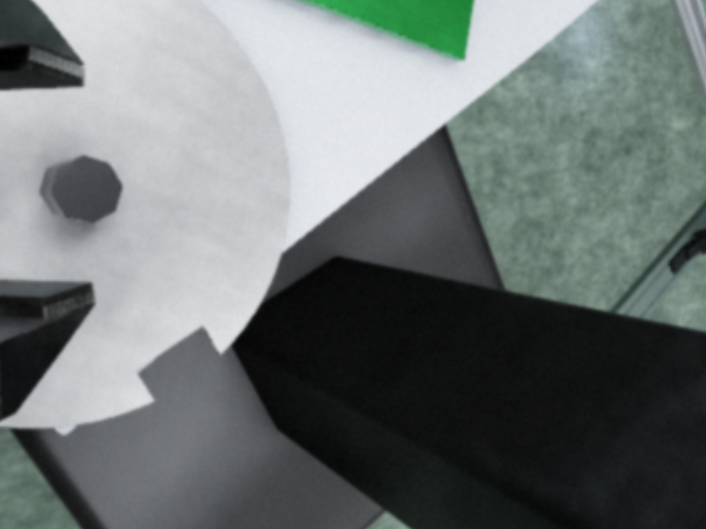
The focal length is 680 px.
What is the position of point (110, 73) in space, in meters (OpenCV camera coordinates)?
(-0.085, -0.067, 0.237)

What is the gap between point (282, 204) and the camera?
0.278m

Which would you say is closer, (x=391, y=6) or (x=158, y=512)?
(x=391, y=6)

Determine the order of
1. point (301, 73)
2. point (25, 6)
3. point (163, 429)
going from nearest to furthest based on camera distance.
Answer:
point (25, 6), point (301, 73), point (163, 429)

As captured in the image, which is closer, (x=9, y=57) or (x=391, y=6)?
(x=9, y=57)

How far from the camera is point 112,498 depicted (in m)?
0.657

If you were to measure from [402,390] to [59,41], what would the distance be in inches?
14.27

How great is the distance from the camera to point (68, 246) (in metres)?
0.236

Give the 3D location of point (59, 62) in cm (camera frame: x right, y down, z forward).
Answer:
(-6.3, -4.3, 14.5)

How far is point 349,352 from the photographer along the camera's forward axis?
542 mm

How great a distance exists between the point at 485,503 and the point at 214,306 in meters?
0.213

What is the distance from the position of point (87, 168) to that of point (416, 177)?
61.6 cm

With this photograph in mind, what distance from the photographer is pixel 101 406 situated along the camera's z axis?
9.73 inches

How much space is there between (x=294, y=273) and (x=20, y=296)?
1.921ft

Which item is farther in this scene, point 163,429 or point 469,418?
point 163,429

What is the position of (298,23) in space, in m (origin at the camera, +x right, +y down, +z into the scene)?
(-0.023, -0.101, 0.282)

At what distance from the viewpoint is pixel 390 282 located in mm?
634

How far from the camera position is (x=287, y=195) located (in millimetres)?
278

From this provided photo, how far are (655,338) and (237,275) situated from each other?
268 millimetres

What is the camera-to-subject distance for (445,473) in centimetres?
41.2

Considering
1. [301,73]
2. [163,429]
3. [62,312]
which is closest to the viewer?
[62,312]

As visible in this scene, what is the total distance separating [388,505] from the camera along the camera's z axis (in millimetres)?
549

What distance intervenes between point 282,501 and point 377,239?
1.028 feet
